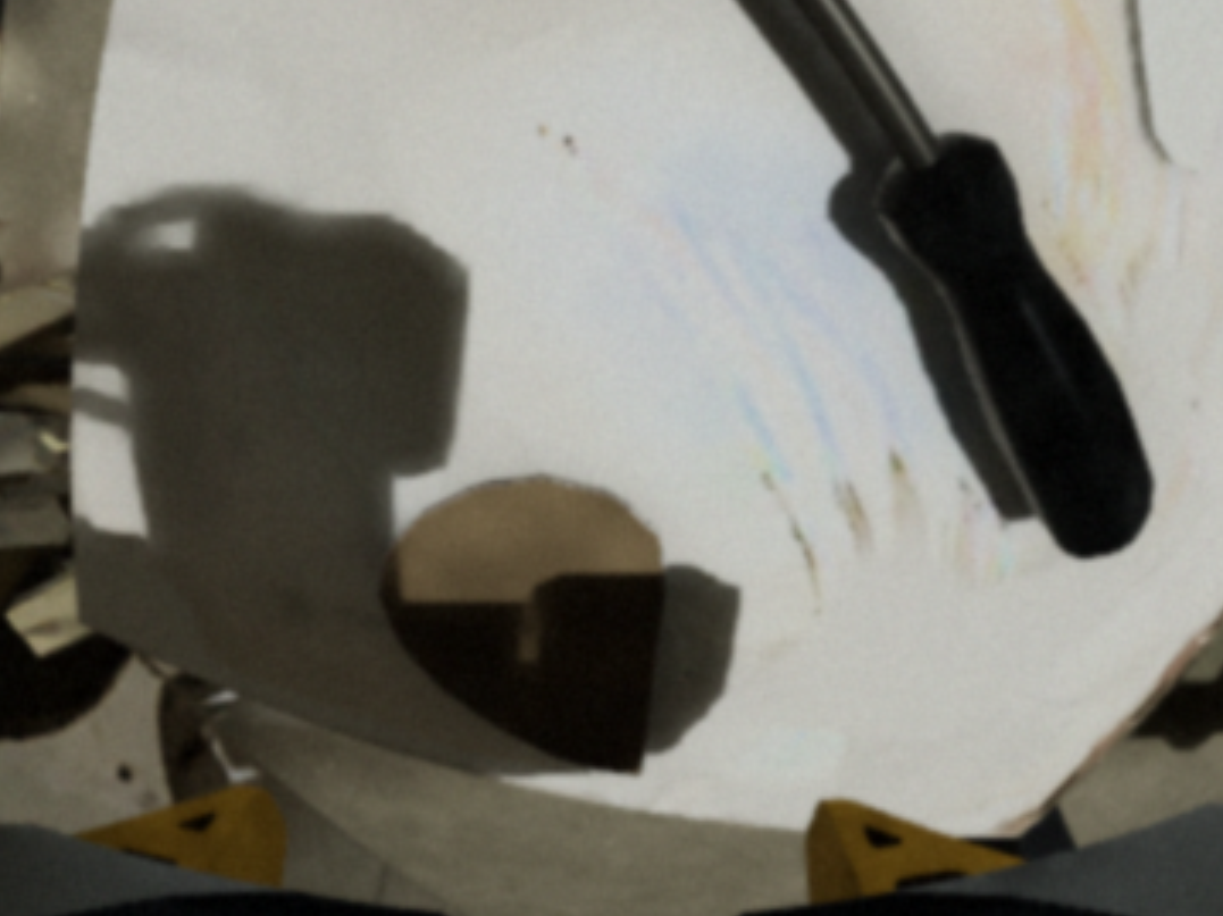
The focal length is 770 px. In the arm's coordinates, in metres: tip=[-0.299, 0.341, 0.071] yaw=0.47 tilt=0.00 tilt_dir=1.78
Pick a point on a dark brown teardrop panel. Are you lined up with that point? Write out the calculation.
Dark brown teardrop panel: pixel (529, 563)
Spot straight below the gripper: (552, 595)
Offset right in the picture ≈ -0.005 m
Offset up in the picture ≈ 0.008 m
Picture right, in the arm's axes = (cos(yaw), sin(yaw)) = (cos(0.47), sin(0.47)) = (0.892, 0.453)
Picture up, in the arm's axes = (-sin(yaw), cos(yaw)) = (-0.453, 0.892)
Move = offset right × picture right + offset up × picture up = -0.005 × (0.892, 0.453) + 0.008 × (-0.453, 0.892) = (-0.008, 0.005) m
New position = tip + move = (-0.299, 0.341) + (-0.008, 0.005) = (-0.307, 0.346) m
Distance to move = √((-0.008)² + 0.005²) = 0.009 m
Lined up (within 0.02 m)? 0.009 < 0.02, so yes
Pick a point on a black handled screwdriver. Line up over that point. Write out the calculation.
Black handled screwdriver: pixel (969, 253)
Spot straight below the gripper: (552, 595)
Offset right in the picture ≈ 0.061 m
Offset up in the picture ≈ 0.076 m
Picture right, in the arm's axes = (cos(yaw), sin(yaw)) = (cos(0.47), sin(0.47)) = (0.892, 0.453)
Picture up, in the arm's axes = (-sin(yaw), cos(yaw)) = (-0.453, 0.892)
Move = offset right × picture right + offset up × picture up = 0.061 × (0.892, 0.453) + 0.076 × (-0.453, 0.892) = (0.020, 0.095) m
New position = tip + move = (-0.299, 0.341) + (0.020, 0.095) = (-0.279, 0.436) m
Distance to move = √(0.020² + 0.095²) = 0.097 m
Already lined up (within 0.02 m)? 0.097 ≥ 0.02, so no
